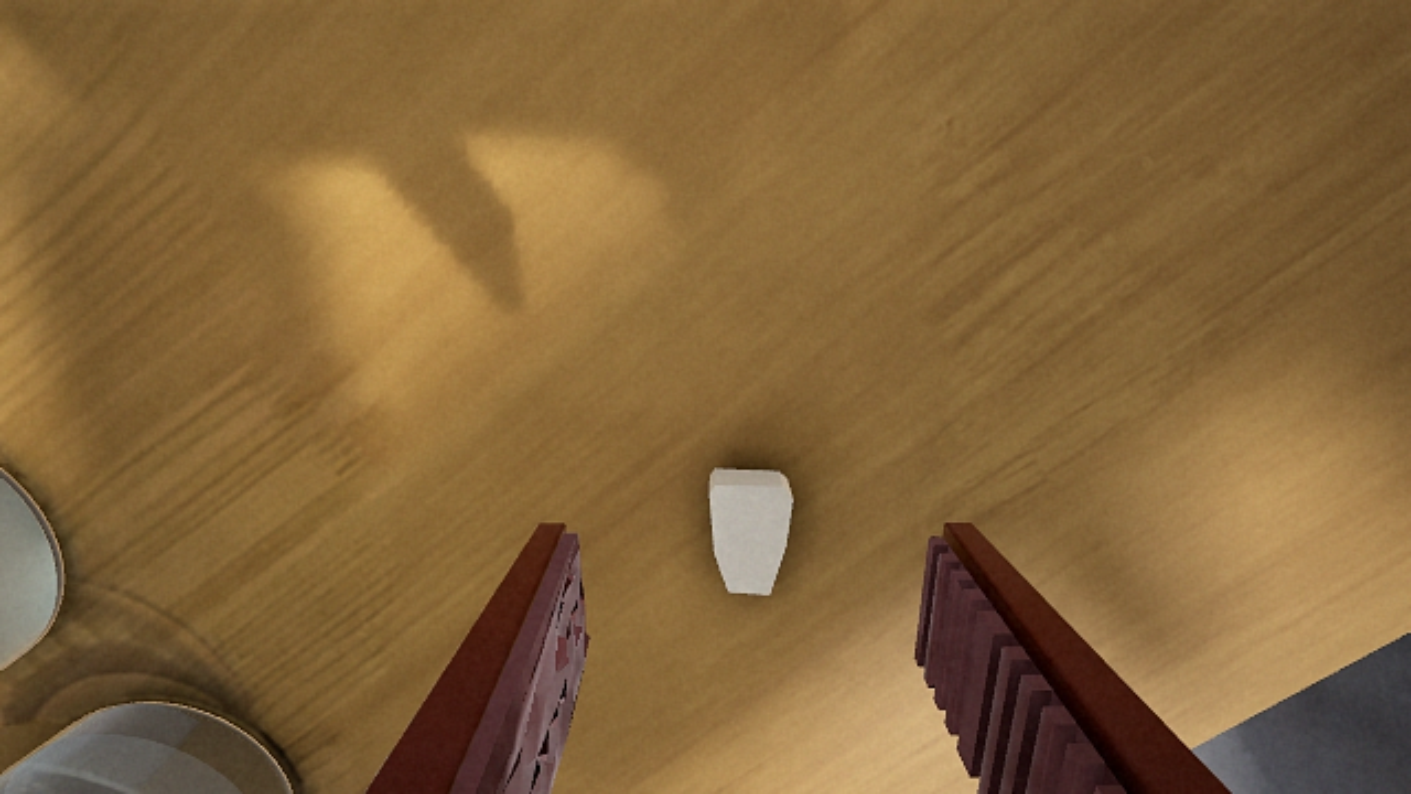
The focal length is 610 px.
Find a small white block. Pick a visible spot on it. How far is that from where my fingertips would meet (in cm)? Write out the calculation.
Where the fingertips would meet: at (754, 594), depth: about 8.9 cm
Small white block: at (746, 563), depth: about 15.9 cm
Ahead = object depth - fingertip depth = 15.9 - 8.9 = 7.0 cm
Right of the fingertips: about 0.4 cm
Down from the fingertips: about 1.5 cm
Total distance = sqrt(ahead^2 + right^2 + down^2) = sqrt(7.0^2 + 0.4^2 + 1.5^2) = 7.2 cm
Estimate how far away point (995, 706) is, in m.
0.065
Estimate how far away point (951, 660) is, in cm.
7.8
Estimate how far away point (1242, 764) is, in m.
0.391
